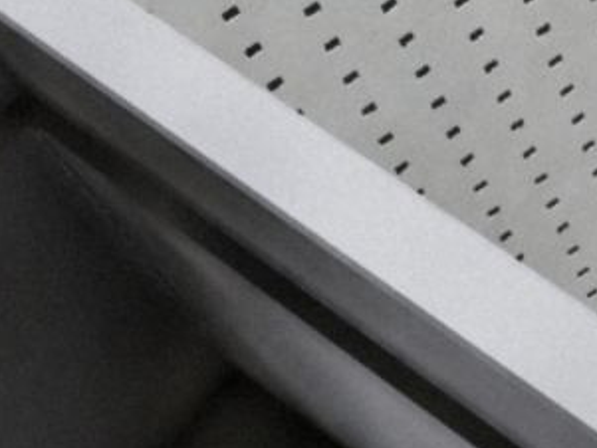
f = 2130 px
Depth of the surface at x=556, y=217 from the viewer? Roughly is fine.
Answer:
144 centimeters
How far into the scene is the surface at x=383, y=278, counting from the camera? Roughly is fine.
Answer:
31 centimeters
Estimate depth: the surface at x=227, y=221. Roughly is fine.
Answer:
36 centimeters
